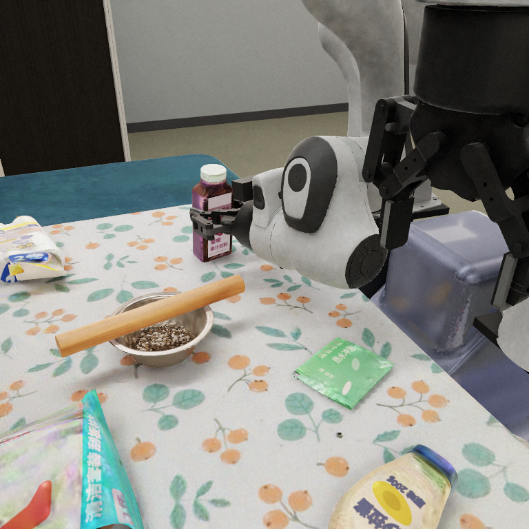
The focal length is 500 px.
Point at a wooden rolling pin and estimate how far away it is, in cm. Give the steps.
Position in the image: (113, 329)
Edge pixels: (57, 347), (244, 283)
Size in the image = √((244 - 57)² + (347 - 283)²) = 198 px
Physical size ≈ 24.1 cm
Depth = focal length × physical size / size in the image = 500 × 24.1 / 198 = 60.9 cm
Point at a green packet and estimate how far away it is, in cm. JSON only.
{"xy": [338, 377], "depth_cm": 59.7}
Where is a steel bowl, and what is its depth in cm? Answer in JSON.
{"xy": [204, 322], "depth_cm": 64.1}
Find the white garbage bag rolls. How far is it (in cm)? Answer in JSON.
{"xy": [29, 237], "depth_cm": 82.4}
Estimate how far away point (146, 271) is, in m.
0.824
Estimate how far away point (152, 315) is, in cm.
60.9
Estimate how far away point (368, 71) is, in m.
0.622
